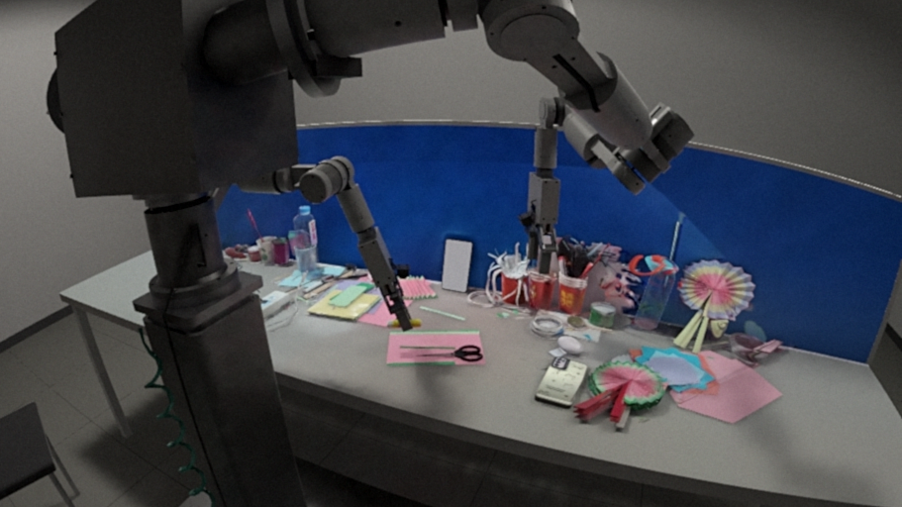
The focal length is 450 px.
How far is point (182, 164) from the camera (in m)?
0.409
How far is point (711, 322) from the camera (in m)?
0.943
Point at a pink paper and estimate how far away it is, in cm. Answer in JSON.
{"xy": [747, 382], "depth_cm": 79.4}
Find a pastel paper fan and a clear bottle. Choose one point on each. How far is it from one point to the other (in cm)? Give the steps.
Pastel paper fan: at (730, 294), depth ~ 90.7 cm
Clear bottle: at (308, 239), depth ~ 136.0 cm
Difference in the image plane ~ 110.4 cm
Depth difference = 136.0 - 90.7 = 45.3 cm
Distance = sqrt(difference in the image plane**2 + depth difference**2) = sqrt(110.4**2 + 45.3**2) = 119.3 cm
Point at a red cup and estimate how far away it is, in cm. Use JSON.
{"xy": [512, 267], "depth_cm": 118.2}
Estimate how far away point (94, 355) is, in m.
1.606
